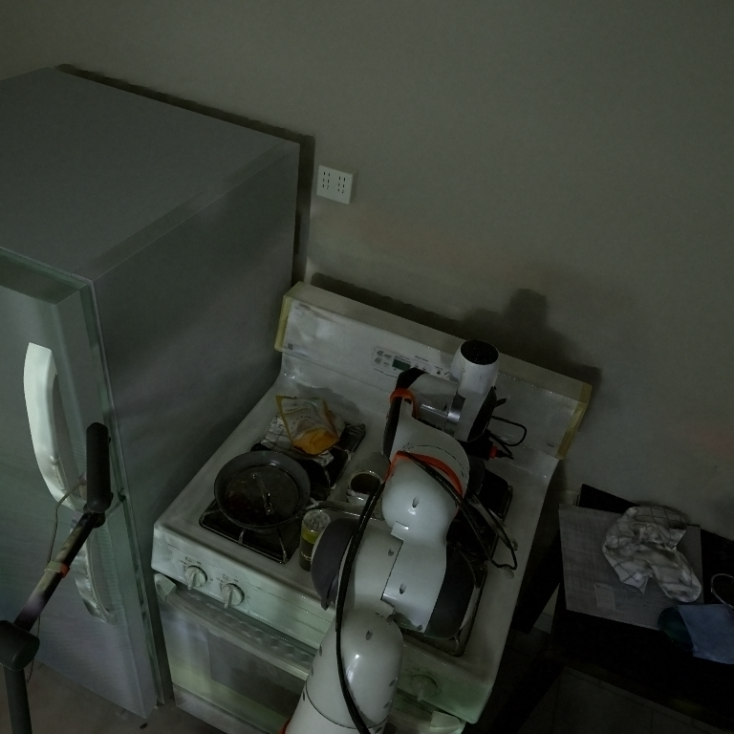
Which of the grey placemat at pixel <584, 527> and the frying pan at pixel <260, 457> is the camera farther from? grey placemat
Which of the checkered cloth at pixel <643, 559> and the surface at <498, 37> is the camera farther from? checkered cloth at pixel <643, 559>
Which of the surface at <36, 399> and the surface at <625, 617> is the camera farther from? surface at <625, 617>
